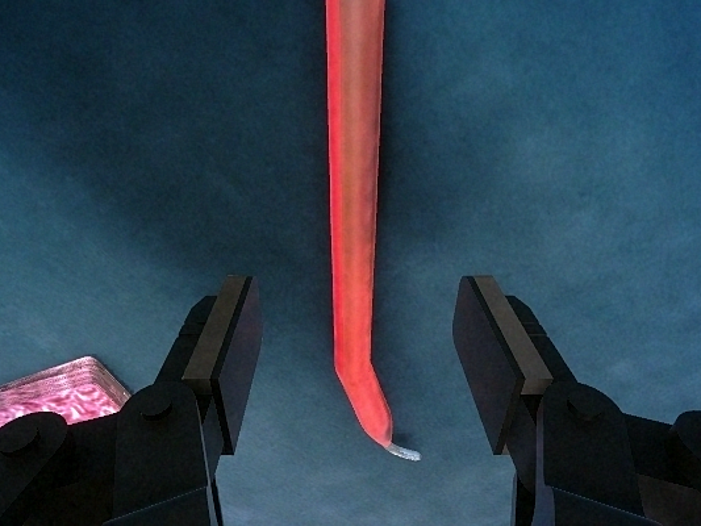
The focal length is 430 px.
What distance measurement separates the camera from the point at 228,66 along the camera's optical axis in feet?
0.365

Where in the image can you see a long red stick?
(355,30)

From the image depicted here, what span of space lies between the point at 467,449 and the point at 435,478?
2.5 cm

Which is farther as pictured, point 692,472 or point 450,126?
point 450,126

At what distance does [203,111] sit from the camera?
117 millimetres

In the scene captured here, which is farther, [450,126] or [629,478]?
[450,126]

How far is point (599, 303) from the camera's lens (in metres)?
0.153

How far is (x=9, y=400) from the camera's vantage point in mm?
165

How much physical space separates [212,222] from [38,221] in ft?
0.181

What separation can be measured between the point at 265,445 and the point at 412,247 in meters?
0.117

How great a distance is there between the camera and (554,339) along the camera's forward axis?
0.531ft

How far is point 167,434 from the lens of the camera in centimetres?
6.4

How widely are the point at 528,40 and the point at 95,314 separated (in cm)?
16.3

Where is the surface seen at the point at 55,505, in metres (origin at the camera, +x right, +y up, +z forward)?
(-0.045, -0.037, 0.063)

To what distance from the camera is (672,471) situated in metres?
0.067

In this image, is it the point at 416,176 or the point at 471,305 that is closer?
the point at 471,305

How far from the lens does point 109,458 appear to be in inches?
2.61

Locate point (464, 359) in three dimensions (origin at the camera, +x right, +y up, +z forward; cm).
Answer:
(2.9, -2.4, 10.7)
